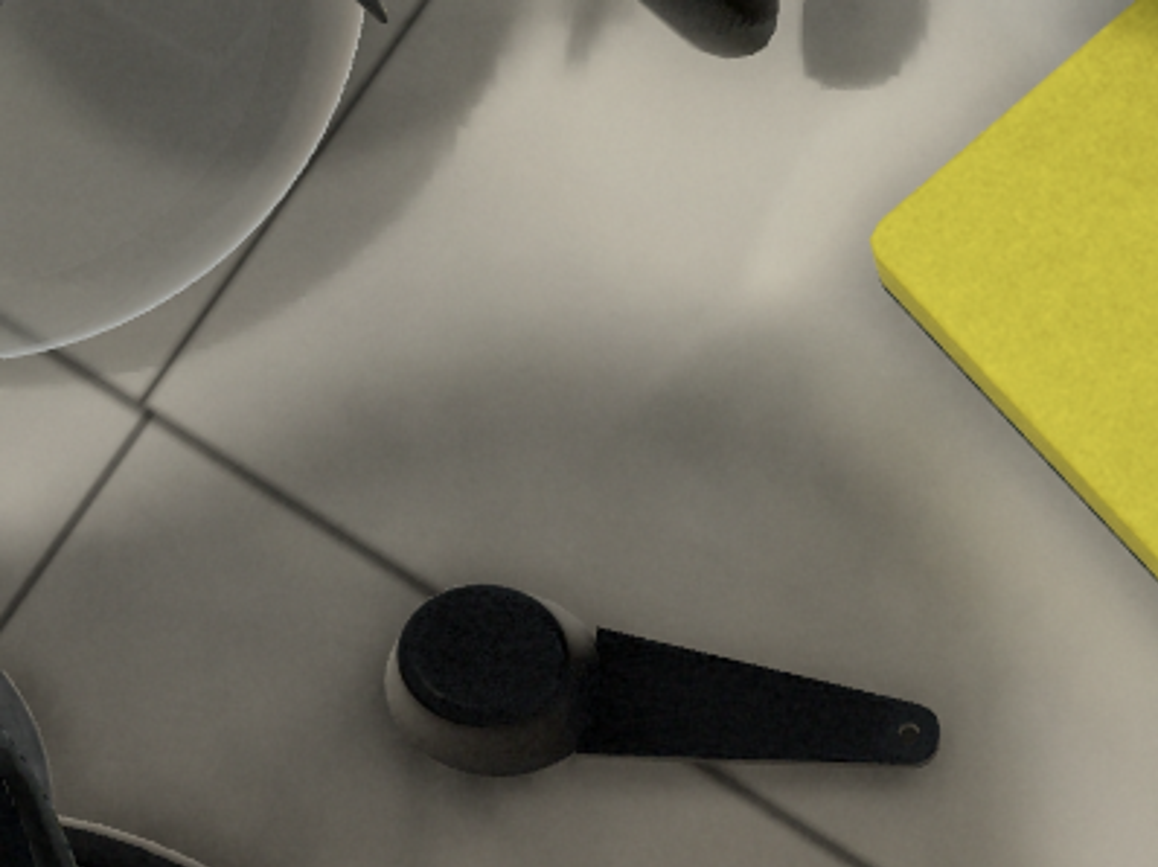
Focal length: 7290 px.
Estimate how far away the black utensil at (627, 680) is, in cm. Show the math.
Real size ≈ 8.0 cm
Edges: (384, 680), (829, 680)
Size in the image = 829 − 384 = 445 px
Distance from the camera = focal length × real size / size in the image = 7290 × 8.0 / 445 = 131.1 cm
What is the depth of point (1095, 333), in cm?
131.0
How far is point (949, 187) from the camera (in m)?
1.319
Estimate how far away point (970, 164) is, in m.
1.320
